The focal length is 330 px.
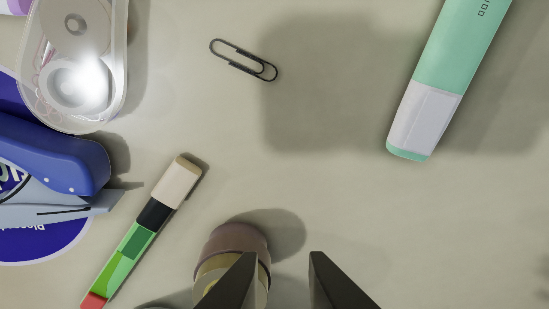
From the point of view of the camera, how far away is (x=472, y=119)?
172 millimetres

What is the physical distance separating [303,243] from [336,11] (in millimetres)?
131

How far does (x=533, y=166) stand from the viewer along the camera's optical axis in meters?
0.183

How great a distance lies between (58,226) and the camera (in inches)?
7.77

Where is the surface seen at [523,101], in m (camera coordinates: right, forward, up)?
(0.126, 0.168, 0.027)

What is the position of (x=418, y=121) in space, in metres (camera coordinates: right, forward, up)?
(0.067, 0.154, 0.015)

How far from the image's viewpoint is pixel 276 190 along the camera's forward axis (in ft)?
0.618

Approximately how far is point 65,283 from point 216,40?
0.185 meters

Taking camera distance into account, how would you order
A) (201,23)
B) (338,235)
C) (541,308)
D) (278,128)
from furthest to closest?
(541,308) → (338,235) → (278,128) → (201,23)

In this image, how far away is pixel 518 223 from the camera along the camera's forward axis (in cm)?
19.8

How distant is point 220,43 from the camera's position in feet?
0.514

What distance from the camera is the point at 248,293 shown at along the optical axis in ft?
0.276

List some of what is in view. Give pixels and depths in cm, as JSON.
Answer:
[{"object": "paper clip", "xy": [252, 55], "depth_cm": 15.7}, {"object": "blue stapler", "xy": [65, 196], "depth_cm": 16.7}, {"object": "mint green highlighter", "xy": [448, 49], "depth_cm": 14.3}, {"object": "clear correction tape", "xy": [72, 50], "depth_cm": 13.9}]

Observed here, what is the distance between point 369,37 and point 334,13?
2.1 centimetres

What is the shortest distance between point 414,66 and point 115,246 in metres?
0.198

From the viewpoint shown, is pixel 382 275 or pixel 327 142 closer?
pixel 327 142

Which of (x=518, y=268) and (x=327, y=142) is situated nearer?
(x=327, y=142)

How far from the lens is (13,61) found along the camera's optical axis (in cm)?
16.0
